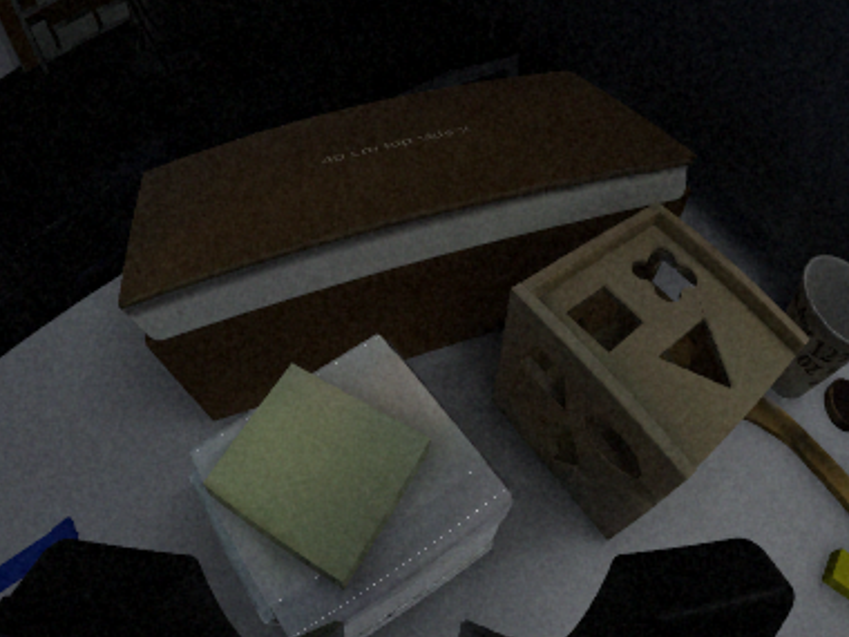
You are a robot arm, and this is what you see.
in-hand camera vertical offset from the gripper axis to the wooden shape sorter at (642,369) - Up: 0.03 meters.
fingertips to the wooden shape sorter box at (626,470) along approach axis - 0.13 meters.
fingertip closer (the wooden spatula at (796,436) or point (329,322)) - Point (329,322).
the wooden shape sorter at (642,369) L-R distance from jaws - Right: 0.13 meters.
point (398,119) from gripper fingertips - 0.37 meters.
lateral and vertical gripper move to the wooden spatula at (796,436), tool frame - Right: 0.34 meters, down: 0.05 meters.
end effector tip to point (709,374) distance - 0.32 meters.
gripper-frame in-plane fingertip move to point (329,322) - Left: 0.05 meters, up: 0.03 meters.
